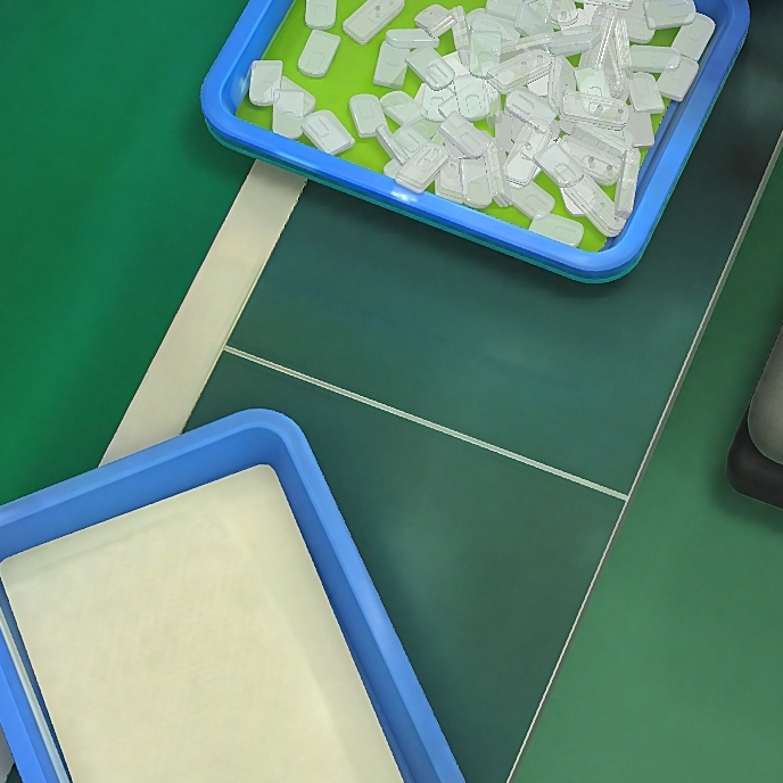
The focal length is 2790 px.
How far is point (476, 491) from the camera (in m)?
1.863
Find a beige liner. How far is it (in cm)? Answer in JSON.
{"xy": [203, 724], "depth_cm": 179.5}
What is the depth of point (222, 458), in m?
1.862
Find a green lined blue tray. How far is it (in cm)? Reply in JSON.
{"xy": [240, 51], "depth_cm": 196.4}
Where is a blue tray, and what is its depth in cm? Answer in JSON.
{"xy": [42, 512], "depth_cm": 183.9}
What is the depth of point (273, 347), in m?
1.920
